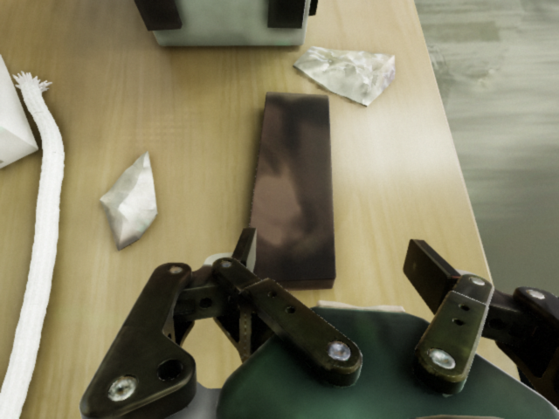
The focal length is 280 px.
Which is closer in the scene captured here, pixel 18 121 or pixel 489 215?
pixel 18 121

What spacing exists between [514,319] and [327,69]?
0.223 metres

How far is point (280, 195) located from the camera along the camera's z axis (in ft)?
0.676

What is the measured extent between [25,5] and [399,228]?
1.295ft

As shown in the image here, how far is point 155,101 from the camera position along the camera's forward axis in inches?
9.41

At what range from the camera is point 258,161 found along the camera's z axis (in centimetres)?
21.3

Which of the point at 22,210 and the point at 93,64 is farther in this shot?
the point at 93,64

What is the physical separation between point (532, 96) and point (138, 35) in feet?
4.872

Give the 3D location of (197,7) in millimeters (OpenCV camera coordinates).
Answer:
(-64, -159, 218)

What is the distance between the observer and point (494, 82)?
1.141 metres

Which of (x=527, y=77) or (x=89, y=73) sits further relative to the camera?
(x=527, y=77)

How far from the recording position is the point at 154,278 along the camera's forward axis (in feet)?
0.327

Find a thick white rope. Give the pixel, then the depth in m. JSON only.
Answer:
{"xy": [16, 399], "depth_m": 0.166}

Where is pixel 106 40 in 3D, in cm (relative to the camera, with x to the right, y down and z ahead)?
(-15.9, -15.5, 25.4)

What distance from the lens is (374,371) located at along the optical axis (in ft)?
0.236

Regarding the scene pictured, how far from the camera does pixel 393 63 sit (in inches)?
10.01

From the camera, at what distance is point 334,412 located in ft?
0.202

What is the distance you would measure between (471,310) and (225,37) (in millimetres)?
266
